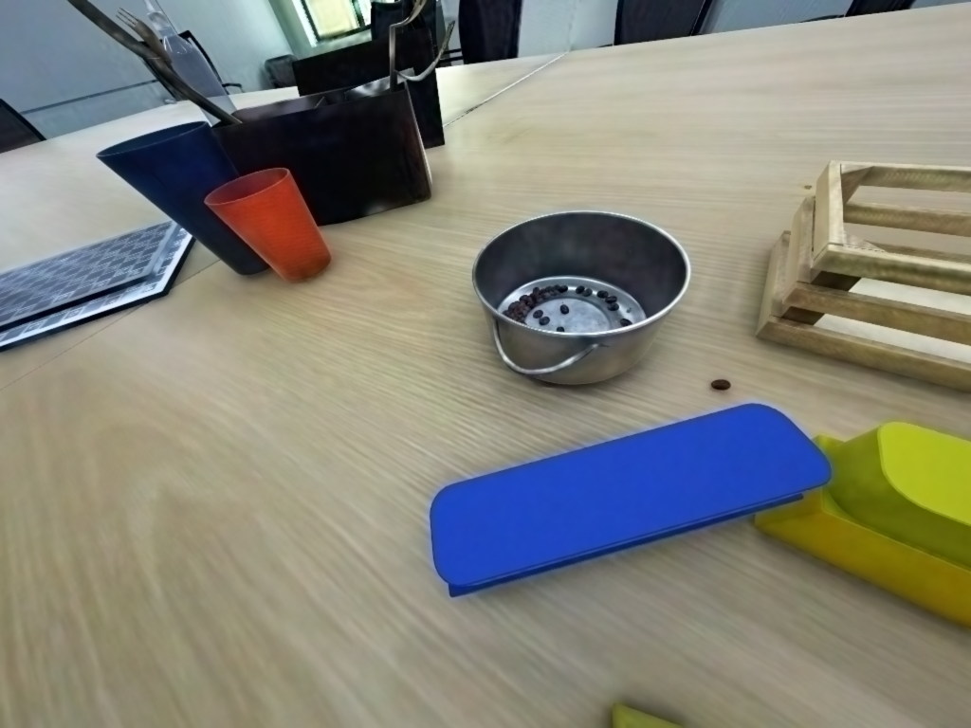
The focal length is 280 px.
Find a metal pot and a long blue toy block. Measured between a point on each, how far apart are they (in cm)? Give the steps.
Metal pot: at (622, 267), depth ≈ 20.9 cm
Long blue toy block: at (727, 478), depth ≈ 8.6 cm
Difference across the image ≈ 10.9 cm
Depth difference = 20.9 - 8.6 = 12.3 cm
Straight-line distance = √(difference across the image² + depth difference²) = √(10.9² + 12.3²) = 16.4 cm
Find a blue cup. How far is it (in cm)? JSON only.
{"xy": [183, 169], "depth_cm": 24.2}
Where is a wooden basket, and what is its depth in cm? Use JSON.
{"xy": [878, 322], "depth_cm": 14.4}
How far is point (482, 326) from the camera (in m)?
0.224
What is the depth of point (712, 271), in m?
0.224
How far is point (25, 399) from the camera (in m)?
0.251
